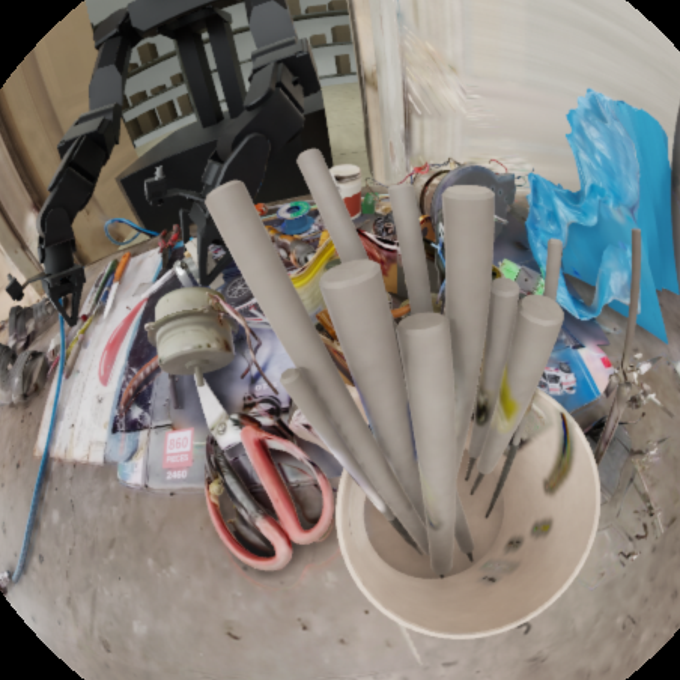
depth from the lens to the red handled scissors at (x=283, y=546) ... 17.5 cm.
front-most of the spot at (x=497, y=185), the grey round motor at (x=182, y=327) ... The grey round motor at (x=182, y=327).
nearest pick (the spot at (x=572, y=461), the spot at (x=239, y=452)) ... The spot at (x=572, y=461).
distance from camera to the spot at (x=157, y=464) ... 24.4 cm.
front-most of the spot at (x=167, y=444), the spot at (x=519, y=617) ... The spot at (x=519, y=617).
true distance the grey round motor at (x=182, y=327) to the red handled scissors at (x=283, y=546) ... 19.3 cm.
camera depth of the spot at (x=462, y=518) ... 13.8 cm.
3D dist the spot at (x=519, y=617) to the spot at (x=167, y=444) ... 30.9 cm.
